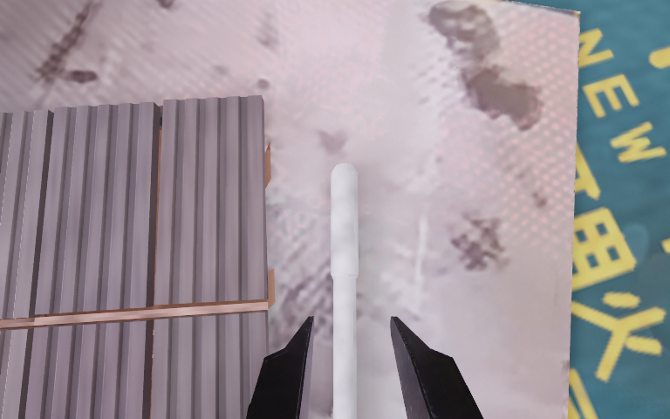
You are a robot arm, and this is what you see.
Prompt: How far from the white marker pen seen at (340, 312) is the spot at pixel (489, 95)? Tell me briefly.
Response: Estimated: 0.132 meters.

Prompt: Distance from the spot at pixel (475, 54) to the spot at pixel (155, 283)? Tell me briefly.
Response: About 0.193 meters, straight-line.

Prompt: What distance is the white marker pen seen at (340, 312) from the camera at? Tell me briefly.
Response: 0.148 meters from the camera.

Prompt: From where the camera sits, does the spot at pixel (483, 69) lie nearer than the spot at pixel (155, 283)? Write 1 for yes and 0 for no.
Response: 0

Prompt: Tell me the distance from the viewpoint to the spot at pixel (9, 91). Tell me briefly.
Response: It's about 0.179 meters away.

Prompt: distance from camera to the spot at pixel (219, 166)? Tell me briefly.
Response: It's roughly 0.158 meters from the lens.

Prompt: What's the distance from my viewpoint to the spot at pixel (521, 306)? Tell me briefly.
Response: 0.159 meters or so.

